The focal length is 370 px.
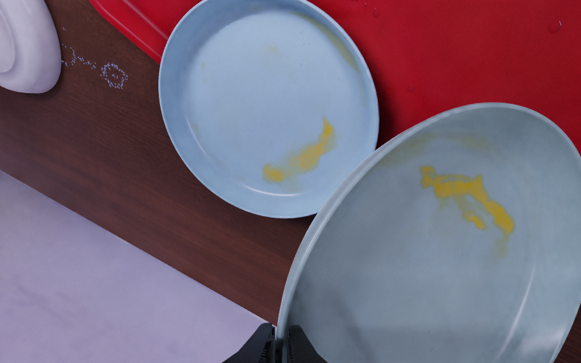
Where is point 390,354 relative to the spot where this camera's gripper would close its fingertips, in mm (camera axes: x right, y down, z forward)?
(53, 24, 37)

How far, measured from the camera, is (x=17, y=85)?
42.5 cm

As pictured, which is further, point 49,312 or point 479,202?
point 49,312

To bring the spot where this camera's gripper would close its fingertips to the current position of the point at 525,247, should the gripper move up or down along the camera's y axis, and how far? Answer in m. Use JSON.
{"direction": "up", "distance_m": 0.026}

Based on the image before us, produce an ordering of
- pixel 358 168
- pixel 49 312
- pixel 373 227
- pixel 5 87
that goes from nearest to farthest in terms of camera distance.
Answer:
pixel 358 168 → pixel 373 227 → pixel 5 87 → pixel 49 312

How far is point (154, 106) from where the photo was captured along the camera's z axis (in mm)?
386

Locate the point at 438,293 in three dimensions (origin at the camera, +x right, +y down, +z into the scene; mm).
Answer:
(76, 58, 191)

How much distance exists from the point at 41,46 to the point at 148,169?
0.165 meters

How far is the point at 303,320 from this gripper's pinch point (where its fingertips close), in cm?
1.4

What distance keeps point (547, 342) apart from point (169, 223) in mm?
422

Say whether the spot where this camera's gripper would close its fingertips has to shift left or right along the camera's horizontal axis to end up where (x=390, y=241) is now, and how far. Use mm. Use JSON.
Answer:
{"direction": "right", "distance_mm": 49}

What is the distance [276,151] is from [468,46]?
16.5 cm

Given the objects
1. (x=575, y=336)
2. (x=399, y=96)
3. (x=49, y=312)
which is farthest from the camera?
(x=49, y=312)

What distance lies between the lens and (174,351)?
477 millimetres

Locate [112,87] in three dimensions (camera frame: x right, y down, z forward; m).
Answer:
(-0.191, -0.100, 0.398)

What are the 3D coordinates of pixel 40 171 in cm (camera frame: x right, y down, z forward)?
(-38.3, -1.5, 57.0)

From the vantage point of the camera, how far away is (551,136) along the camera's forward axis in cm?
17.1

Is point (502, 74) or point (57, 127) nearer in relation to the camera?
point (502, 74)

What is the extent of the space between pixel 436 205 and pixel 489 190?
35 mm

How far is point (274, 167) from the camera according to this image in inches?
13.15

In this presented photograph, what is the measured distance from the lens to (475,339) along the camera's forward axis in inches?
8.38

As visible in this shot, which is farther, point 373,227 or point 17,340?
point 17,340

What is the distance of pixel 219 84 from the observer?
1.028 ft

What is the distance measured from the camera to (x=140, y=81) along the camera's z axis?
0.375 meters

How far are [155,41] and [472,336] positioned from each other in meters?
0.325

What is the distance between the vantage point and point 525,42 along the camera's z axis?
220 mm
